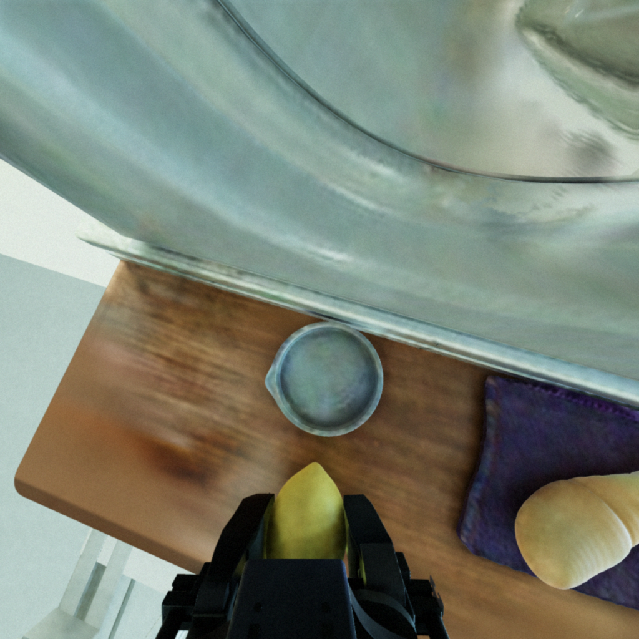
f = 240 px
greater camera distance (the spot at pixel [191, 184], the spot at pixel [160, 455]): the spot at pixel [160, 455]
depth to the beige tapered cylinder at [596, 531]: 11.0 centimeters
the spot at pixel [404, 351] vs the spot at pixel [543, 327] closest: the spot at pixel [543, 327]
depth at the spot at pixel [435, 380]: 16.9 centimeters
est. distance the beige tapered cylinder at [596, 531] to the spot at pixel [191, 184]: 22.3 centimeters
lens-to-spot at pixel [389, 233] distance: 9.8 centimeters
